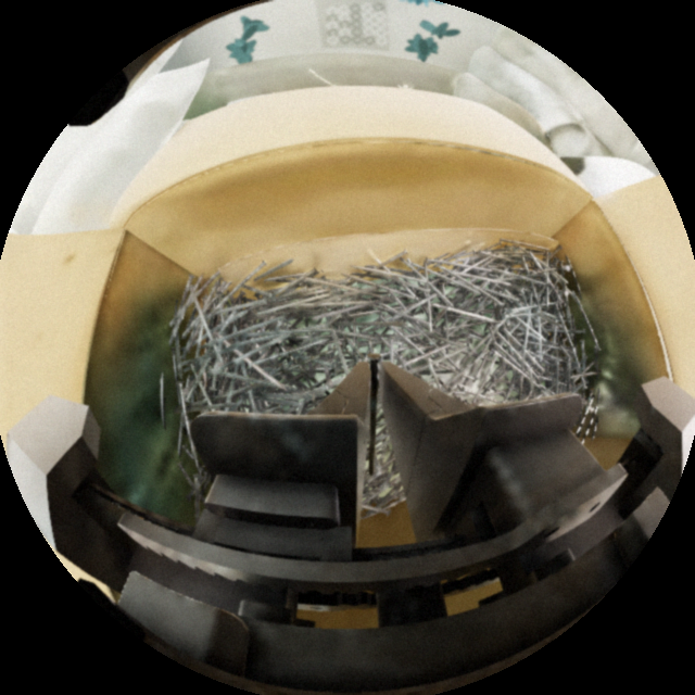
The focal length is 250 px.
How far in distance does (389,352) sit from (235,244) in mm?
170

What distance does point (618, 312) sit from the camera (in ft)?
0.456

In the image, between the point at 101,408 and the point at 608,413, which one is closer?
the point at 101,408

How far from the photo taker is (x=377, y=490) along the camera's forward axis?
0.185m

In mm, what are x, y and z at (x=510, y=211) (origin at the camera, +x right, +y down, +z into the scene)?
(173, -145, 193)

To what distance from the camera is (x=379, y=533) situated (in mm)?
153

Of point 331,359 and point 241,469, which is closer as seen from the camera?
point 241,469

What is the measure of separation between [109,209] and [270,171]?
0.744ft

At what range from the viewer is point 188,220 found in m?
0.145

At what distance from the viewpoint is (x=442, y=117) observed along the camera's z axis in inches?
5.67

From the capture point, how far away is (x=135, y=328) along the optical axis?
0.393 ft

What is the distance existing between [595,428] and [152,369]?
0.423 m

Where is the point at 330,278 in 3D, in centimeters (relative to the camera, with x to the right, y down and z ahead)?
(-1.6, -6.6, 23.1)

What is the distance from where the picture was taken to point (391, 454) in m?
0.202

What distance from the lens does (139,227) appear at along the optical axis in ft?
0.390

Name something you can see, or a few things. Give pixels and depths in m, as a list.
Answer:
- loose nail (373, 421): 0.114 m

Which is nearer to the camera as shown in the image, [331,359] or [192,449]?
[192,449]

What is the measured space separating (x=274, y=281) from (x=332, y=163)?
118 mm
